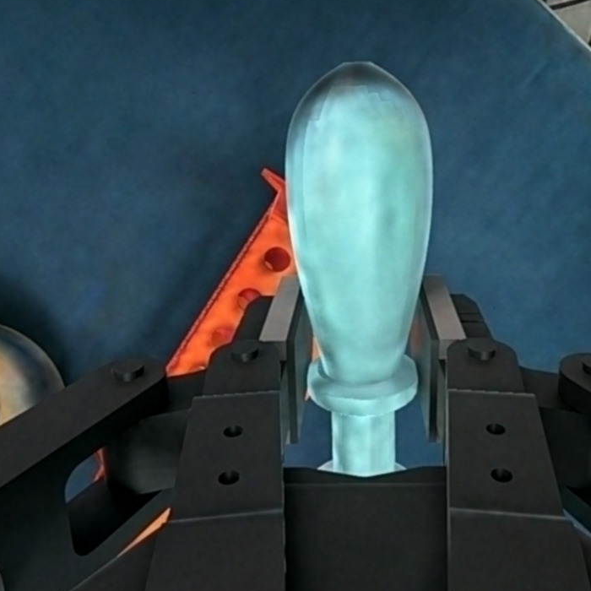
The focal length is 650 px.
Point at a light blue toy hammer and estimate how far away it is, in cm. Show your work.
Pixel: (369, 203)
Edges: (297, 269), (423, 269)
Apparent size = 423 - 297 = 126 px
True size ~ 2.6 cm
Depth = focal length * true size / apparent size = 650 * 2.6 / 126 = 13.4 cm
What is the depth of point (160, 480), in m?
0.107
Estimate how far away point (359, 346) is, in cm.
13.5
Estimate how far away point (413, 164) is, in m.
0.125
